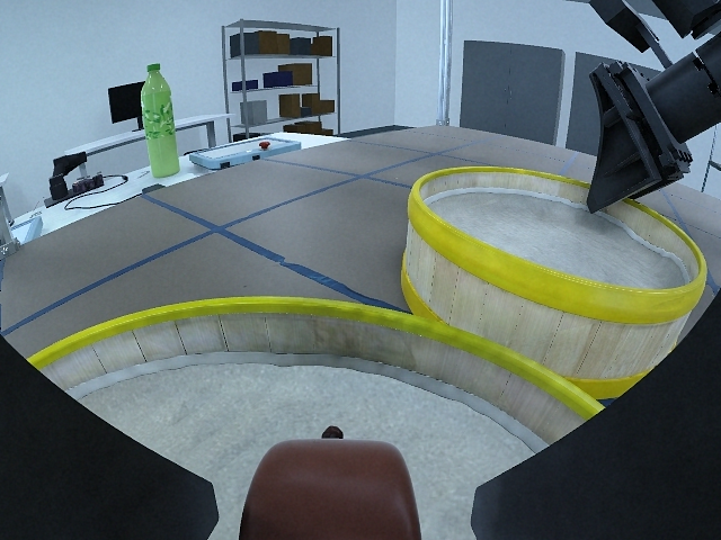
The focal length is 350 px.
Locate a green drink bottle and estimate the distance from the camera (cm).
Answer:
[159,134], 80.4 cm

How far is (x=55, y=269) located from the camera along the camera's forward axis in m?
0.266

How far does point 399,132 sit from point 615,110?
0.756 metres

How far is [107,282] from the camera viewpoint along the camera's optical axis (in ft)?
0.811

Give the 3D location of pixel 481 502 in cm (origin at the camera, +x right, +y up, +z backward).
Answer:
(2.6, -5.0, -6.1)

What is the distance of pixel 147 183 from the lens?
0.831m

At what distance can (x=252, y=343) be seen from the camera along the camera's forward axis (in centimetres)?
12.9

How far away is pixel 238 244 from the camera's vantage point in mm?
305

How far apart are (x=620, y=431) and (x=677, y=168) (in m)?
0.271

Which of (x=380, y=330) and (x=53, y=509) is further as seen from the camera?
(x=380, y=330)

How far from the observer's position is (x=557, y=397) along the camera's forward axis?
0.084m

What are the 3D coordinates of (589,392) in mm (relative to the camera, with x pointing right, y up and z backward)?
(118, -63, -148)

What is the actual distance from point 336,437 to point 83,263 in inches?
13.03

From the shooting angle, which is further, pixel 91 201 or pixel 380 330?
pixel 91 201

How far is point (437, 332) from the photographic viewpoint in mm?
106

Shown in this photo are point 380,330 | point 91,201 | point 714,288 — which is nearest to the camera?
point 380,330

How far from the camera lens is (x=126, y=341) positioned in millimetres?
109

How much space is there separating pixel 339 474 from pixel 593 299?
124 mm
